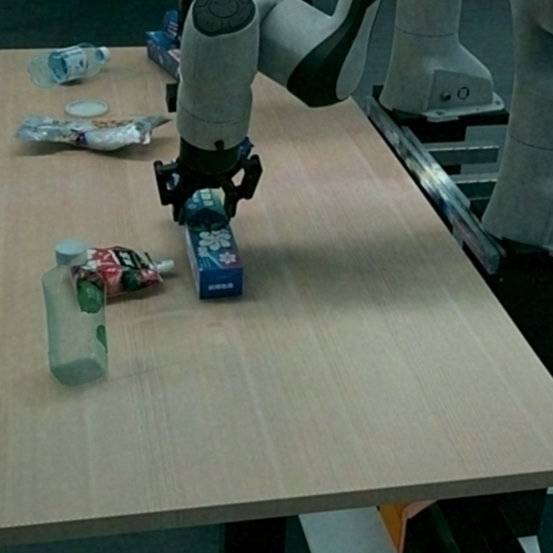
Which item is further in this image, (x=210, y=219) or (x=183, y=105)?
(x=210, y=219)

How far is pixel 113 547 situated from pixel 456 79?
1034 mm

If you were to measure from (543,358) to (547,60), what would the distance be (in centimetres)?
43.5

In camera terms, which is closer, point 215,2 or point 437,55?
point 215,2

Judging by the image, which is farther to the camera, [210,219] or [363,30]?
[210,219]

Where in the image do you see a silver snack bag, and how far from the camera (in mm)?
(112,134), 1711 mm

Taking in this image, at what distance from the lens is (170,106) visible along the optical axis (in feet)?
4.40

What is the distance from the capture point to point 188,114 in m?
1.25

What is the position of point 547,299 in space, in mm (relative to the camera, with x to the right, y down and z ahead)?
(383, 33, 1523)

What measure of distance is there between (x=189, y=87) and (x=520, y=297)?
0.58 m

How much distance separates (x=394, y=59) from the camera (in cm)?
190.3

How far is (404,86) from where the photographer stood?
1898mm

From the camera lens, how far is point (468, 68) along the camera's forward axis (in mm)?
1894

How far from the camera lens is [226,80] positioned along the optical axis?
1.20 metres

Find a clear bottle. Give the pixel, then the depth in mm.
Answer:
(79,348), 1153 mm

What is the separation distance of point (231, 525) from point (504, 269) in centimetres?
54.3

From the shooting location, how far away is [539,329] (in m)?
1.55

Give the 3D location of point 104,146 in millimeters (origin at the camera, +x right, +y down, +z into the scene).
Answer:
(-272, -207, 1717)

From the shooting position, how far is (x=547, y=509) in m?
2.08

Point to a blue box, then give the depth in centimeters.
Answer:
(211, 260), 133.7 centimeters
